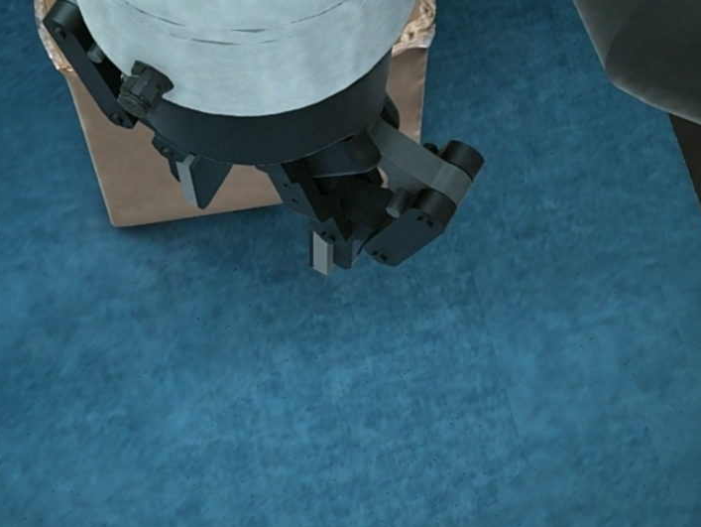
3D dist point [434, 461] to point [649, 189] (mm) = 163
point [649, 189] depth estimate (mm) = 886
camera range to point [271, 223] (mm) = 876
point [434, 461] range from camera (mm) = 839
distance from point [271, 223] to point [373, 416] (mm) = 101
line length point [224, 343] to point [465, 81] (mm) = 169
